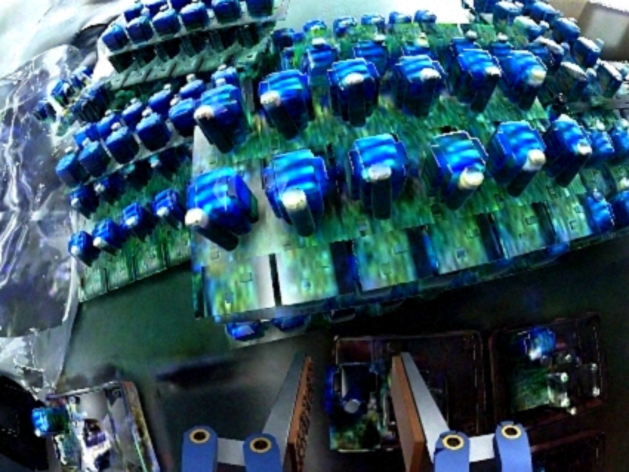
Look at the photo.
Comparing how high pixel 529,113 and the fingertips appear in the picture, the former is higher.
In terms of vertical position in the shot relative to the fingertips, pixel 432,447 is further down.
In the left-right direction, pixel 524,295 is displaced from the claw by 13.1 centimetres to the right.
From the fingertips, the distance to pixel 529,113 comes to 15.7 centimetres.
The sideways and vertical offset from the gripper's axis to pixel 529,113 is 9.3 centimetres to the right and 12.3 centimetres up.
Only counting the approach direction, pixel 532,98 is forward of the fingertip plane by 1.8 centimetres.
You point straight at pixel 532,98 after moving 8.8 centimetres to the right and 12.8 centimetres up.
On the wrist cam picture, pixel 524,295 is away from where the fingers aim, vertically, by 0.3 centimetres up.
